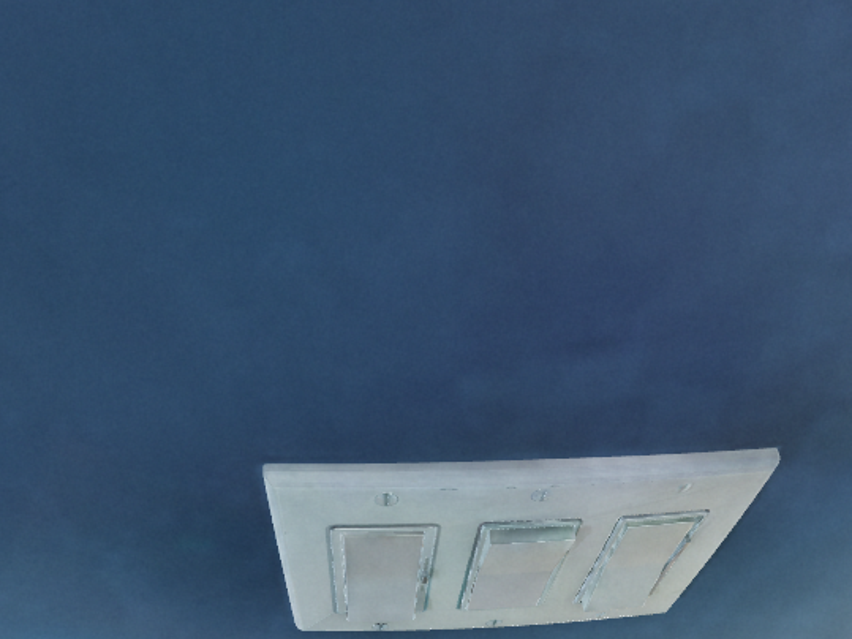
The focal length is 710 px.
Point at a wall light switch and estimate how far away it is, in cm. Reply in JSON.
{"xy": [342, 497], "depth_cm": 19.9}
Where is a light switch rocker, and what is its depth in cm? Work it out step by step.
Position in the image: (391, 574)
Endpoints: (344, 576), (418, 576)
Apparent size = 418 - 344 = 74 px
Real size: about 2.5 cm
Distance from the camera = focal length * real size / apparent size = 710 * 2.5 / 74 = 24.0 cm
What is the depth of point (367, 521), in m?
0.209
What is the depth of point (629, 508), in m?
0.210
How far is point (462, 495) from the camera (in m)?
0.200
